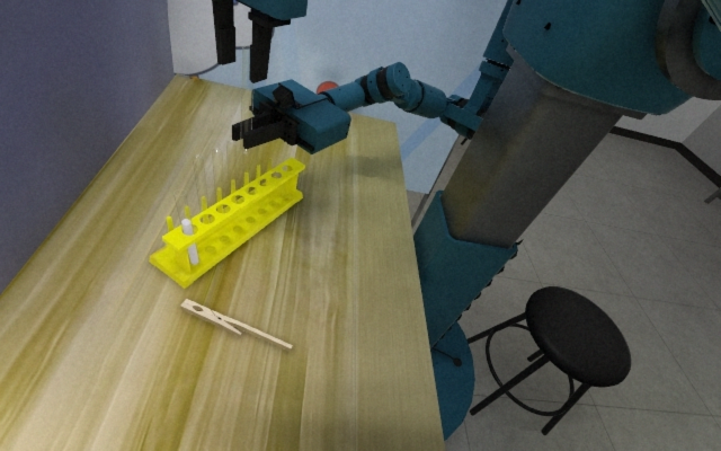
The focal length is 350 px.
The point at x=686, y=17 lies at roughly 269 mm from the camera.
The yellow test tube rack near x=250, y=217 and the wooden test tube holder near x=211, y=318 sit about 213 mm from each other.
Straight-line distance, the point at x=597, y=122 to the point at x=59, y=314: 766 mm.
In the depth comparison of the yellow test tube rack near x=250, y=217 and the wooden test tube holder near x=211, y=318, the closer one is the wooden test tube holder.
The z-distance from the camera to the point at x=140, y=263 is 556 mm.
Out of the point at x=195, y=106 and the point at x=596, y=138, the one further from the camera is the point at x=195, y=106.
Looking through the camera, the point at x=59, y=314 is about 476 mm away.
